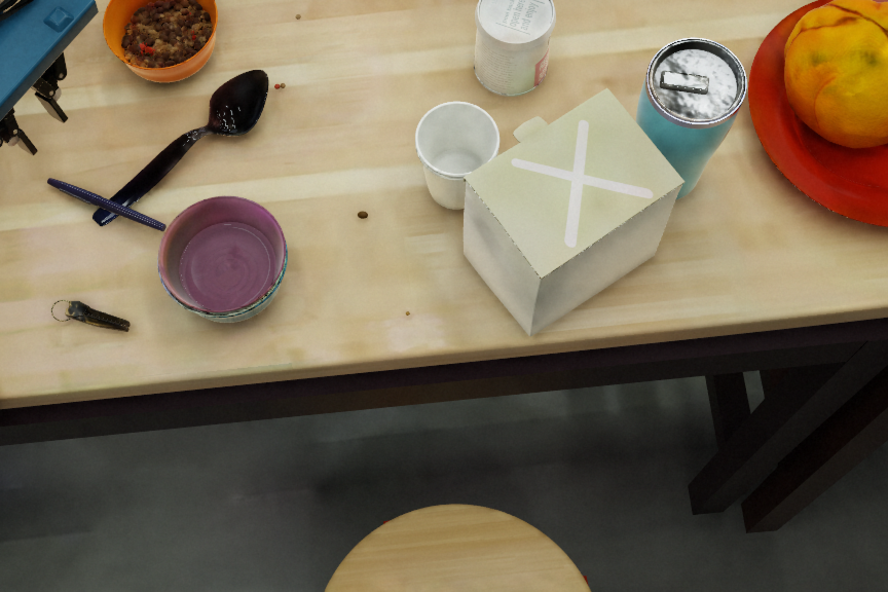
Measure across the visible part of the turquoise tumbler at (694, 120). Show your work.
Physical size ≈ 8.6 cm
Edge pixels: (640, 93), (726, 136)
Size in the image = √((726 - 640)² + (136 - 93)²) = 96 px
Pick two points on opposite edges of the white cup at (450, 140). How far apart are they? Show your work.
Physical size ≈ 7.9 cm
Edge pixels: (421, 158), (491, 116)
Size in the image = √((491 - 421)² + (158 - 116)²) = 82 px
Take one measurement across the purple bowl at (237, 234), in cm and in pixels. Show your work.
Physical size ≈ 12.0 cm
Edge pixels: (177, 299), (267, 209)
Size in the image = √((267 - 177)² + (299 - 209)²) = 127 px
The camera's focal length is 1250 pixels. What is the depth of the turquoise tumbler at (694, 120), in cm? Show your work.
Depth = focal length × physical size / size in the image = 1250 × 8.6 / 96 = 112.0 cm
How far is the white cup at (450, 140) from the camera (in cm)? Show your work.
Depth = focal length × physical size / size in the image = 1250 × 7.9 / 82 = 120.4 cm
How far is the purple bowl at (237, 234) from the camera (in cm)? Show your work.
Depth = focal length × physical size / size in the image = 1250 × 12.0 / 127 = 118.1 cm
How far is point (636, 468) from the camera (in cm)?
211.6
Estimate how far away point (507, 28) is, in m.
1.207
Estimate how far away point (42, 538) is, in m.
2.136
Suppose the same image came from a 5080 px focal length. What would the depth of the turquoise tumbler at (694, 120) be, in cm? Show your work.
Depth = focal length × physical size / size in the image = 5080 × 8.6 / 96 = 455.1 cm
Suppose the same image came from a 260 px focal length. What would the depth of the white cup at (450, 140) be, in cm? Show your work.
Depth = focal length × physical size / size in the image = 260 × 7.9 / 82 = 25.0 cm
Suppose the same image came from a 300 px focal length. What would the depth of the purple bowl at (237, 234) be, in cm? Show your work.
Depth = focal length × physical size / size in the image = 300 × 12.0 / 127 = 28.3 cm
